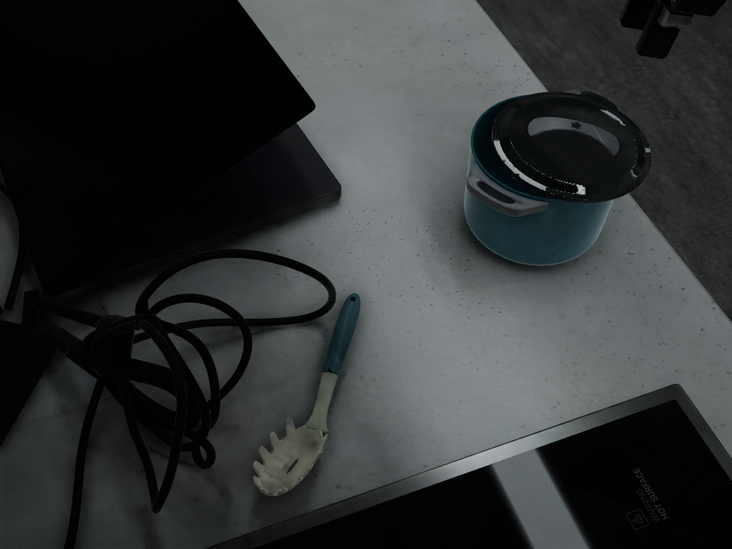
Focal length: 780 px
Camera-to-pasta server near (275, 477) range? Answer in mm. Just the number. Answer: 487
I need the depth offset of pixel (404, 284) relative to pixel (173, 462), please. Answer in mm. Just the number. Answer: 149
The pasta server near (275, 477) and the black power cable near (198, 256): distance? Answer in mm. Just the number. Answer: 145
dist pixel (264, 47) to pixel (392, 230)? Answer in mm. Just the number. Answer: 170
